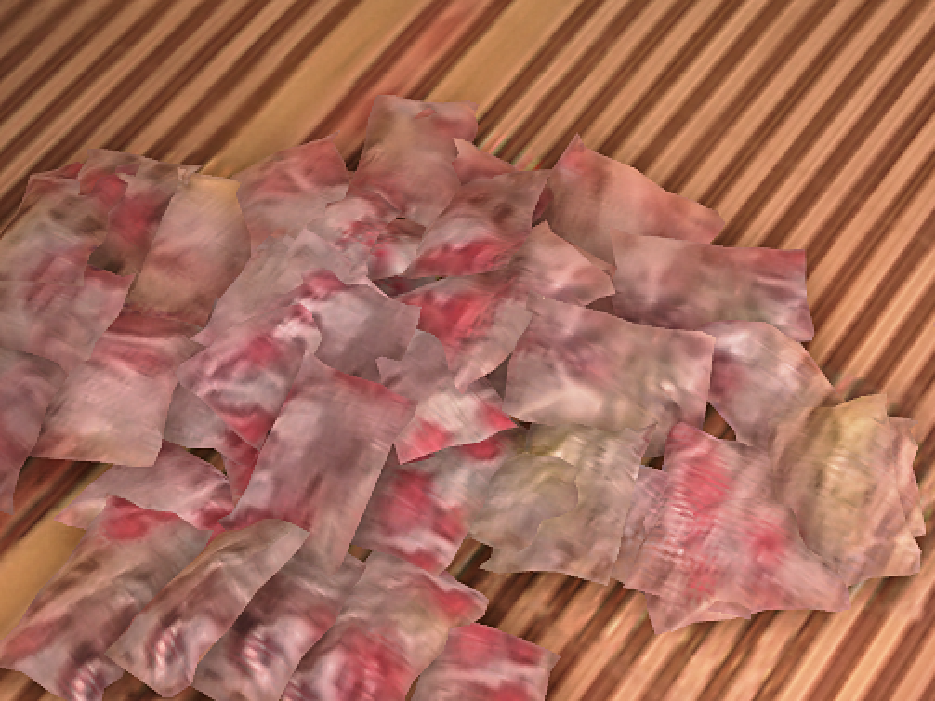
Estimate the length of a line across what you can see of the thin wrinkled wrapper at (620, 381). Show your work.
Physical size ~ 4.4 cm
Endpoints: (511, 355), (706, 402)
Apparent size = sqrt((706 - 511)**2 + (402 - 355)**2) = 201 px
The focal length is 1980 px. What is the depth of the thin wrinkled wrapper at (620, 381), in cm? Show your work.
Distance from the camera = focal length * physical size / apparent size = 1980 * 4.4 / 201 = 43.3 cm
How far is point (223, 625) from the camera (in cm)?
39.4
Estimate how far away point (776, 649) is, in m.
0.412
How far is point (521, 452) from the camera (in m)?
0.432
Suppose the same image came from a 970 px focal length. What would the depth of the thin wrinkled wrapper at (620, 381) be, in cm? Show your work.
Distance from the camera = focal length * physical size / apparent size = 970 * 4.4 / 201 = 21.2 cm
